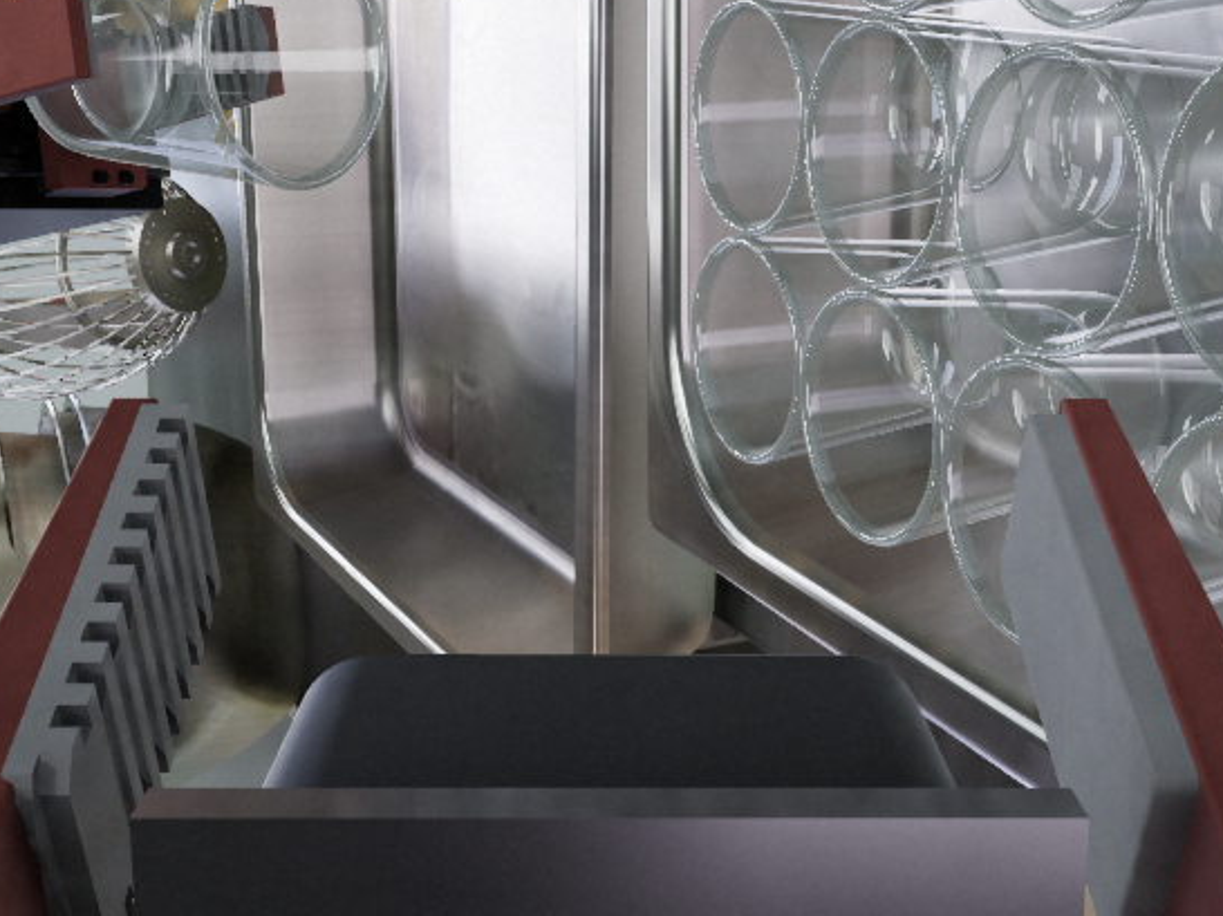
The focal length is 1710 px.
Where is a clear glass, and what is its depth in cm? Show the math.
Pixel: (240, 61)
Endpoints: (89, 23), (387, 68)
Apparent span = sqrt((387 - 89)^2 + (68 - 23)^2) = 301 px
Real span ≈ 5.9 cm
Depth = focal length * real span / apparent span = 1710 * 5.9 / 301 = 33.5 cm
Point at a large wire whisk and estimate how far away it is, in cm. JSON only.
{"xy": [180, 276], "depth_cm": 117.9}
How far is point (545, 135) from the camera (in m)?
0.614
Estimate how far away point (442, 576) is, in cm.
66.0
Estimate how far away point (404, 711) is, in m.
0.060
